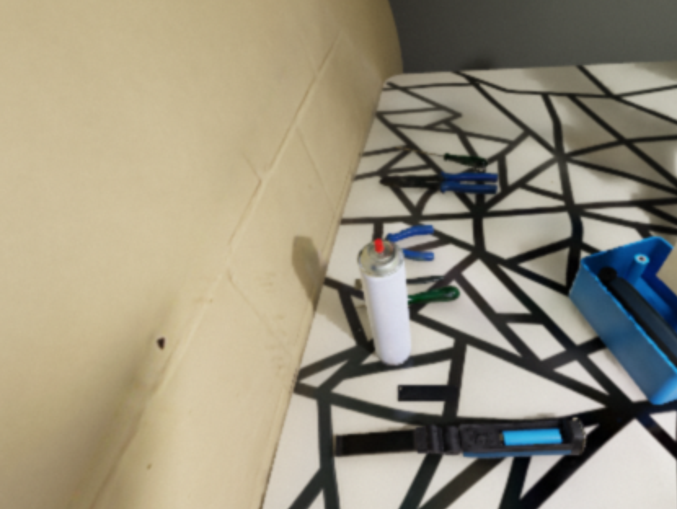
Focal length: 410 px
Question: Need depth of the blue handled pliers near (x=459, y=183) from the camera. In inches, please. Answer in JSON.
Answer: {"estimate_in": 32}

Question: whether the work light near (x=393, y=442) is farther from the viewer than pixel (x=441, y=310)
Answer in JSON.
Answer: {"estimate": false}

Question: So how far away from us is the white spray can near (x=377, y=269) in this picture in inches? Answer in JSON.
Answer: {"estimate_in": 17}

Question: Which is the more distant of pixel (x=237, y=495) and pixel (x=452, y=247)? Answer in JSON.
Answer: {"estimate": "pixel (x=452, y=247)"}

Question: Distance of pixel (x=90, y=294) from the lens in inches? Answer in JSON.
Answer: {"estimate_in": 14}

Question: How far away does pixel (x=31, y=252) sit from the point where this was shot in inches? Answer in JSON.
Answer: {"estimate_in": 12}

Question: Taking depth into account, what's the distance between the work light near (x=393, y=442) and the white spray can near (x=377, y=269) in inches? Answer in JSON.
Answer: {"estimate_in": 9}

